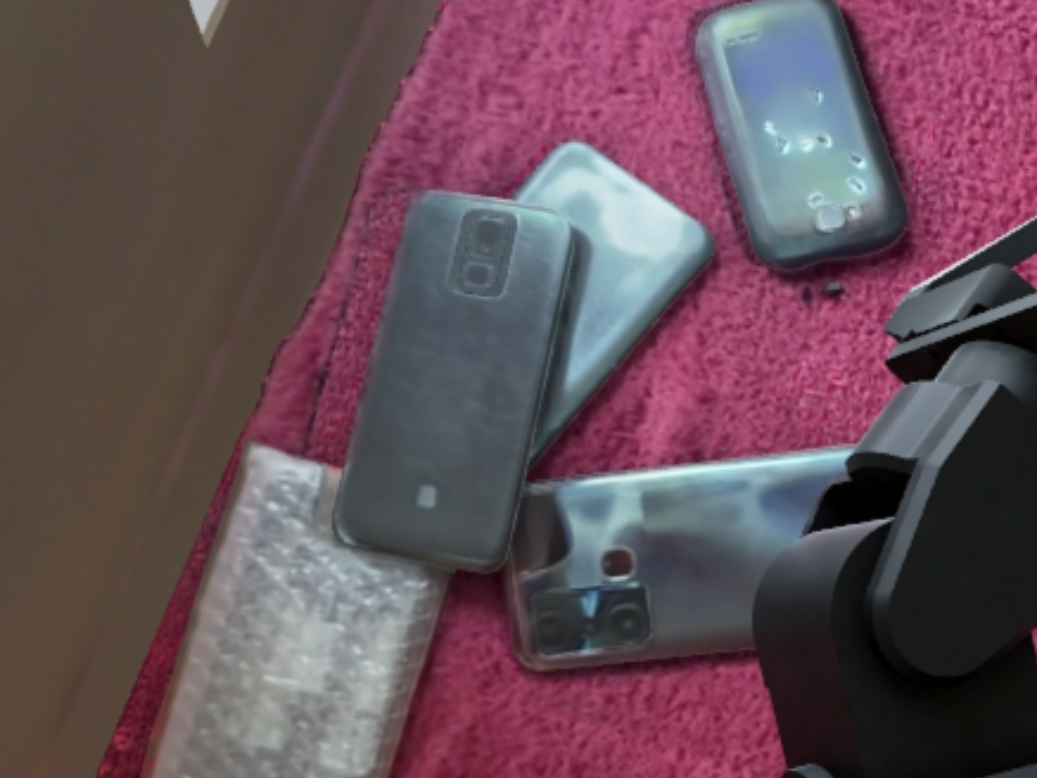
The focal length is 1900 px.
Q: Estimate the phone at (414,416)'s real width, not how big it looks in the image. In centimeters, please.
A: It's about 7.1 cm across.
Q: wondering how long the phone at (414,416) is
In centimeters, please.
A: My estimate is 15.5 cm.
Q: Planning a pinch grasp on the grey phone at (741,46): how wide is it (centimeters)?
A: Somewhere near 6.2 cm.
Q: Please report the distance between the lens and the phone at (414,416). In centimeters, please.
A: Approximately 75.0 cm.
